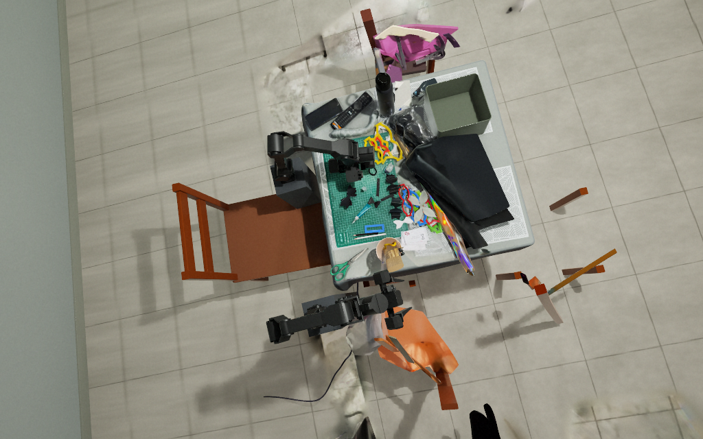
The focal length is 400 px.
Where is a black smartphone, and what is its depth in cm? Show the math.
Location: (318, 115)
Opposite edges: (307, 123), (340, 104)
Span in the image = sqrt((340 - 307)^2 + (123 - 104)^2) = 38 px
Real span: about 16.7 cm
Distance from the camera = focal length * real span / span in the image = 400 * 16.7 / 38 = 175.8 cm
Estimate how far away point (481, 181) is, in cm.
155.5
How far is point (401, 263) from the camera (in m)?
1.33
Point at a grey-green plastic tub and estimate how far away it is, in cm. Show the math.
Location: (455, 112)
Opposite edges: (427, 117), (486, 101)
Span in the image = sqrt((486 - 427)^2 + (117 - 101)^2) = 61 px
Real span: about 24.1 cm
Distance from the camera = focal length * real span / span in the image = 400 * 24.1 / 61 = 158.0 cm
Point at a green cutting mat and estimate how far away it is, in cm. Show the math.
Location: (346, 228)
Opposite edges: (329, 200), (389, 191)
Span in the image = sqrt((389 - 329)^2 + (200 - 191)^2) = 61 px
Real span: about 25.7 cm
Distance from the camera = focal length * real span / span in the image = 400 * 25.7 / 61 = 168.5 cm
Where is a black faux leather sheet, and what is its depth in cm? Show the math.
Location: (447, 160)
Opposite edges: (434, 139), (495, 224)
Span in the image = sqrt((495 - 434)^2 + (224 - 139)^2) = 105 px
Real span: about 40.8 cm
Distance from the camera = focal length * real span / span in the image = 400 * 40.8 / 105 = 155.4 cm
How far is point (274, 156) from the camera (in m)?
1.38
